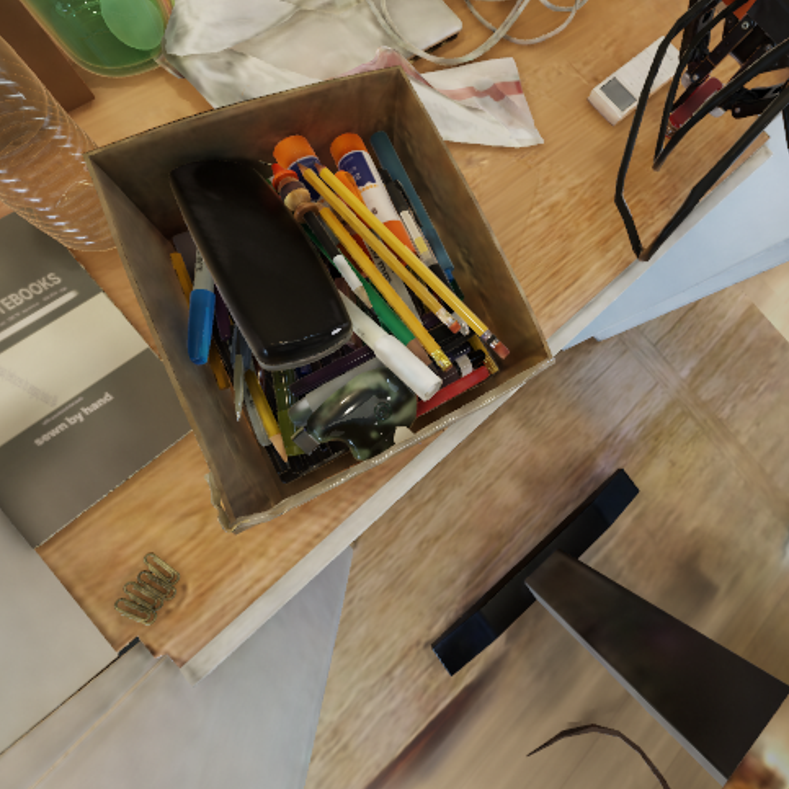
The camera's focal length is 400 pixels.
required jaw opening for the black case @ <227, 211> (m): 0.06
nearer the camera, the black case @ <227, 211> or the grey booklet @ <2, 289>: black case
